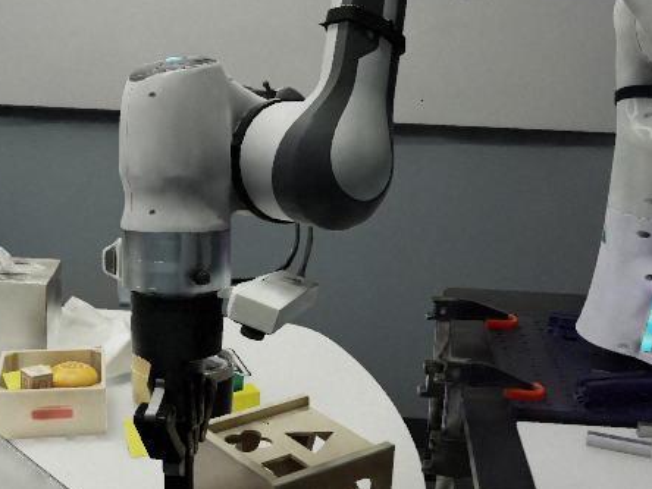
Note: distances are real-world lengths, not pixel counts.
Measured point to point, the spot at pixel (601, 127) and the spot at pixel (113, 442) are 1.63 m apart.
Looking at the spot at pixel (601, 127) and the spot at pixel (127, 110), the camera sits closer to the spot at pixel (127, 110).
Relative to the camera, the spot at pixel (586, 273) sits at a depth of 2.62 m.
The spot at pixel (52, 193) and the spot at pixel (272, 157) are 1.93 m apart.
